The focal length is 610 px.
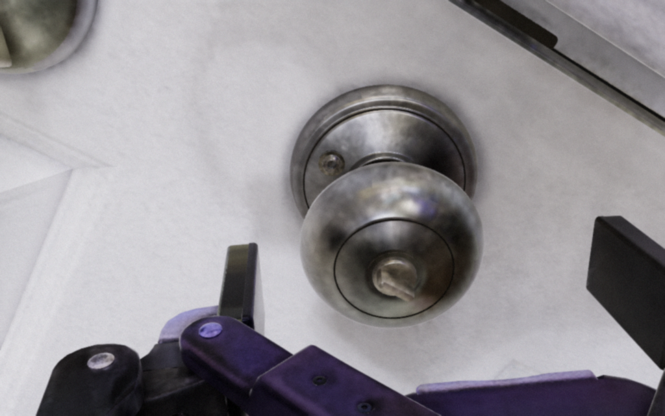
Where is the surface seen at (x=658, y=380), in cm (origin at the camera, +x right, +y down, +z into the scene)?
(14.2, 7.5, 26.6)

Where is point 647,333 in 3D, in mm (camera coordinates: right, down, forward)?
(71, 28, 137)

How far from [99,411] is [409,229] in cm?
9.1

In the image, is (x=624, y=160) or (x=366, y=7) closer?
(x=366, y=7)

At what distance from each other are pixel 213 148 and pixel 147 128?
2.4 centimetres

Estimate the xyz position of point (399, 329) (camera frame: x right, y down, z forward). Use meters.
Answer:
(0.028, 0.051, 0.255)

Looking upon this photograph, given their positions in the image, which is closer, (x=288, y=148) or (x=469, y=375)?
(x=288, y=148)

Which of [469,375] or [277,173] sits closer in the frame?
[277,173]

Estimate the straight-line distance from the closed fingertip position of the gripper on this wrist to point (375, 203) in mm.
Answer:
22

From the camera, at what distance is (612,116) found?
20.8cm

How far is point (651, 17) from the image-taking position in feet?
0.575

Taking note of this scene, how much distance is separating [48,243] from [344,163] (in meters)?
0.129

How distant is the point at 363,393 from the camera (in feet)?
0.287

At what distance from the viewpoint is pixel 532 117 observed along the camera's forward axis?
0.686 feet

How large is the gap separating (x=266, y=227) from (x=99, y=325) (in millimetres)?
88

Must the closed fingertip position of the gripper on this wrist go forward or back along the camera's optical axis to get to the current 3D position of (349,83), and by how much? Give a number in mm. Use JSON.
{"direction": "forward", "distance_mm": 31}

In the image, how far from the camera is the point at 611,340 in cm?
25.6

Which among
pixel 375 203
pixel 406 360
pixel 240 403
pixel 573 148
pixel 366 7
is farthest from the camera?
pixel 406 360

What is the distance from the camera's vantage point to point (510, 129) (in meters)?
0.211

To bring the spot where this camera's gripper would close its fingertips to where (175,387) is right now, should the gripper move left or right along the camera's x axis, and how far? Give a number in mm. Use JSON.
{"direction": "left", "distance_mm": 51}

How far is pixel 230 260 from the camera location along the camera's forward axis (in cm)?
14.5

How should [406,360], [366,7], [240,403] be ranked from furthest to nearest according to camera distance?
1. [406,360]
2. [366,7]
3. [240,403]

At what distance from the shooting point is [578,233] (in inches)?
9.09

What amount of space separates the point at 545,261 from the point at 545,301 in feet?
0.064

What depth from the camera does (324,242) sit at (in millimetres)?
166

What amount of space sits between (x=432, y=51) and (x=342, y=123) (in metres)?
0.037

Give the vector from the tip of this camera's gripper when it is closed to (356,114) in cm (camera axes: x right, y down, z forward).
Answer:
(-1.5, -4.2, 2.7)
